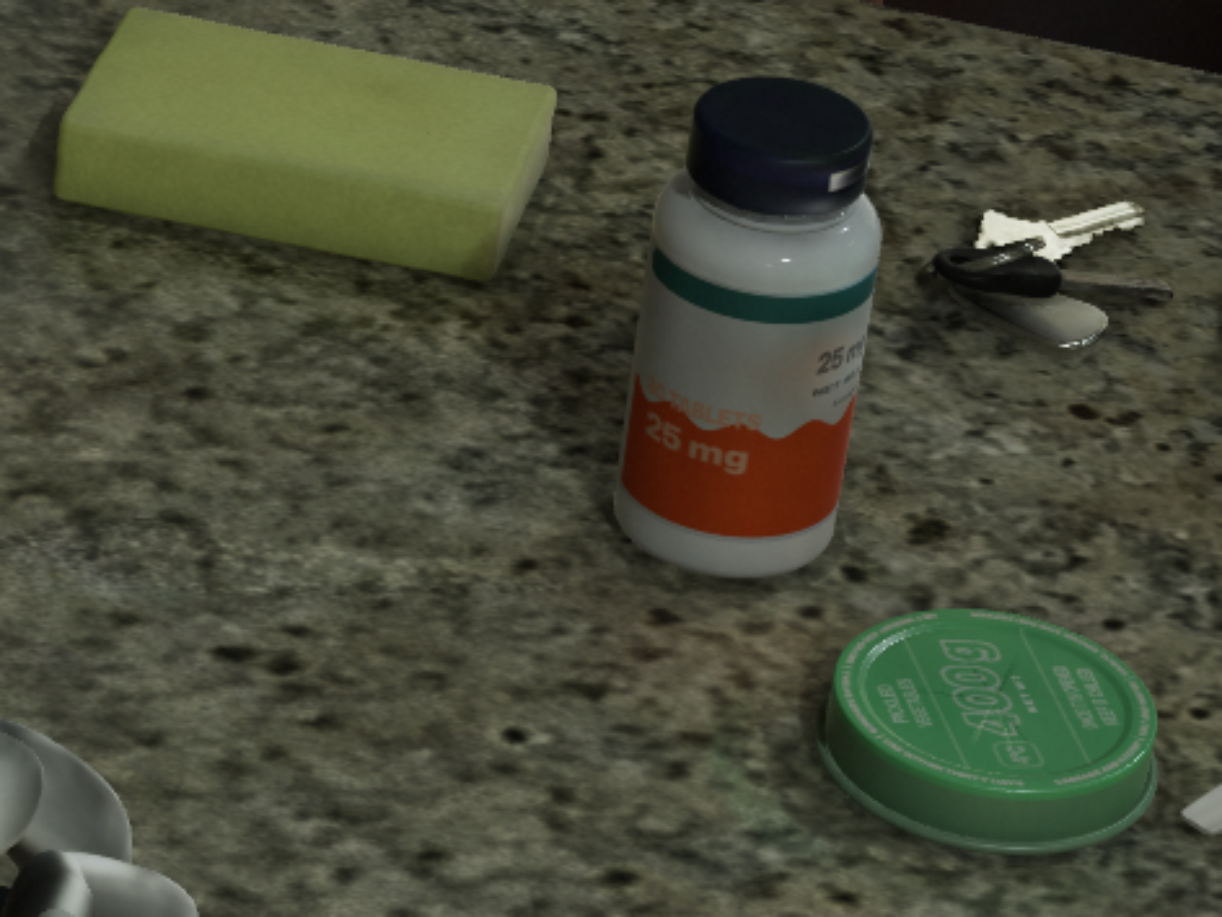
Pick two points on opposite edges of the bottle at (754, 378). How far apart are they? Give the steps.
True size ≈ 5.0 cm
Endpoints: (632, 362), (856, 393)
Size in pixels = √((856 − 632)² + (393 − 362)²) = 226 px
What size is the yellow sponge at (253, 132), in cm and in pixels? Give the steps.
True size ≈ 11.6 cm
Endpoints: (72, 98), (535, 187)
Size in pixels = √((535 − 72)² + (187 − 98)²) = 471 px
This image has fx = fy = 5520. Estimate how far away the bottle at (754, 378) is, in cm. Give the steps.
Distance = focal length × true size / size in pixels = 5520 × 5.0 / 226 = 122.1 cm
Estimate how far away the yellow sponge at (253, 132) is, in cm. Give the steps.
Distance = focal length × true size / size in pixels = 5520 × 11.6 / 471 = 135.9 cm
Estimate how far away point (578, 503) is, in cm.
126.5
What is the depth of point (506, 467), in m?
1.276
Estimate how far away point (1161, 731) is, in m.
1.207
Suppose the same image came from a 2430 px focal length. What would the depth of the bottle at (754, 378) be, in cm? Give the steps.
Distance = focal length × true size / size in pixels = 2430 × 5.0 / 226 = 53.8 cm
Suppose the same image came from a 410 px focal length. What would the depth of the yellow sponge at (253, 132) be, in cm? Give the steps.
Distance = focal length × true size / size in pixels = 410 × 11.6 / 471 = 10.1 cm
